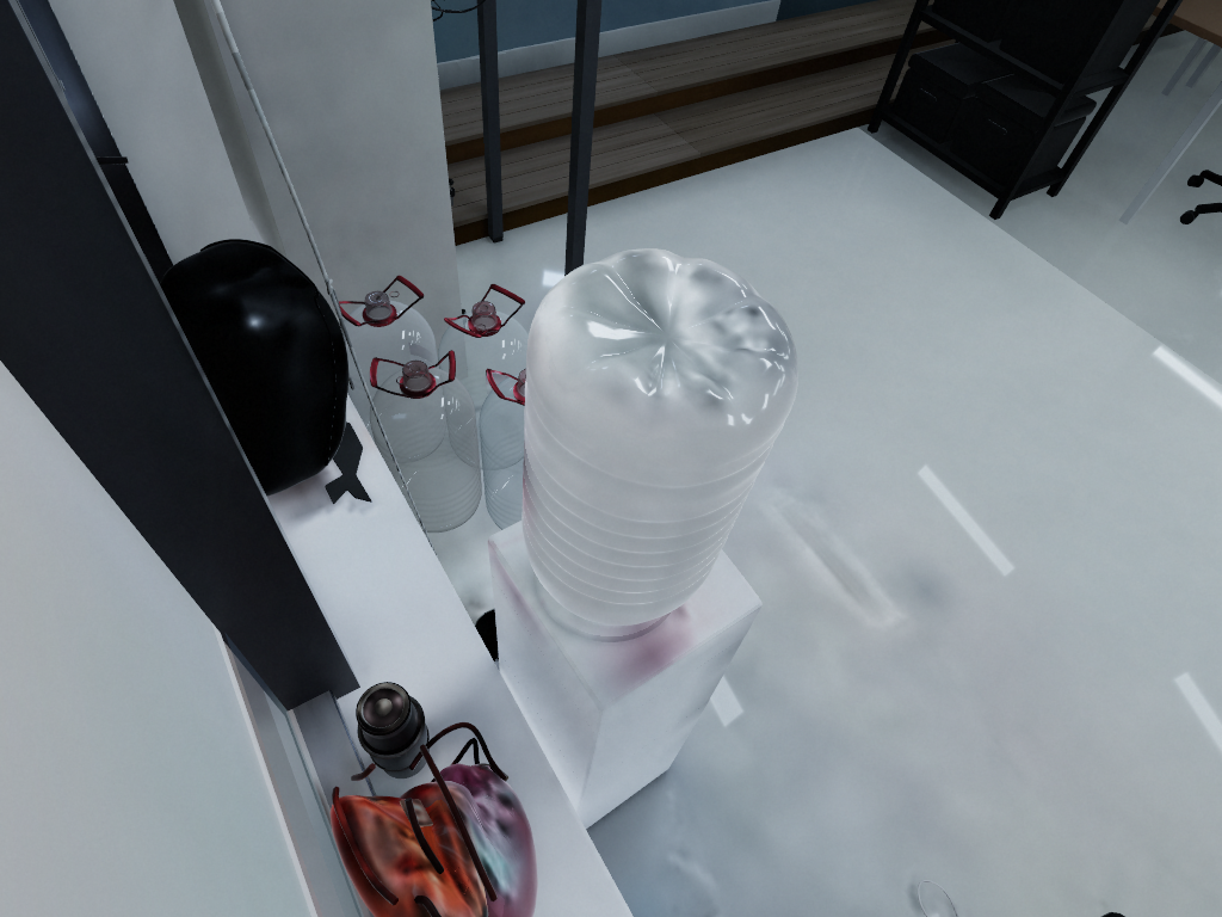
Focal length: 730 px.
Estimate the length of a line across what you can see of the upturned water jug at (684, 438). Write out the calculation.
True span ≈ 23.2 cm
Edge pixels: (524, 432), (774, 442)
Apparent span = √((774 - 524)² + (442 - 432)²) = 250 px
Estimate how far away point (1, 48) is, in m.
0.449
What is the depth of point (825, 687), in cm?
185.3
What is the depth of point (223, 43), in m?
1.355
